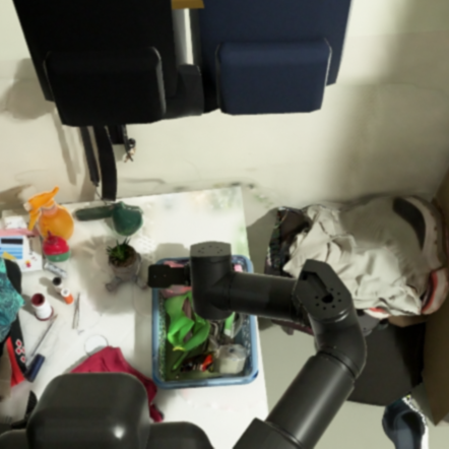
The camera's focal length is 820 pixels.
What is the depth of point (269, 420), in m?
1.239
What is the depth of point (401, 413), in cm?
237.4
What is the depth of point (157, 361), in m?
1.726
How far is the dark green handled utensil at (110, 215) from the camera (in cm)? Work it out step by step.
Physical span ≈ 14.2 cm
Opposite edges: (86, 208), (143, 225)
Span in pixels = sqrt((143 - 86)^2 + (225 - 208)^2) = 59 px
Distance from the camera = focal length * physical span / span in pixels = 820 * 14.2 / 59 = 197.4 cm
